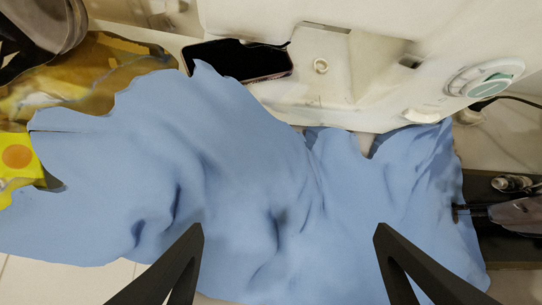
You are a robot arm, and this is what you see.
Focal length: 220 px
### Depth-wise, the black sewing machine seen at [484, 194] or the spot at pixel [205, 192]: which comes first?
The spot at pixel [205, 192].

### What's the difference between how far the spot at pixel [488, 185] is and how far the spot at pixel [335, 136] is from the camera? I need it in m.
Approx. 0.056 m.

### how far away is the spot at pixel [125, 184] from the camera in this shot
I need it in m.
Approx. 0.224 m.

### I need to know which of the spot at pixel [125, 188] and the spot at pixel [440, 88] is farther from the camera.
The spot at pixel [440, 88].

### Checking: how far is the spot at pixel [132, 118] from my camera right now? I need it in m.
Approx. 0.239 m.

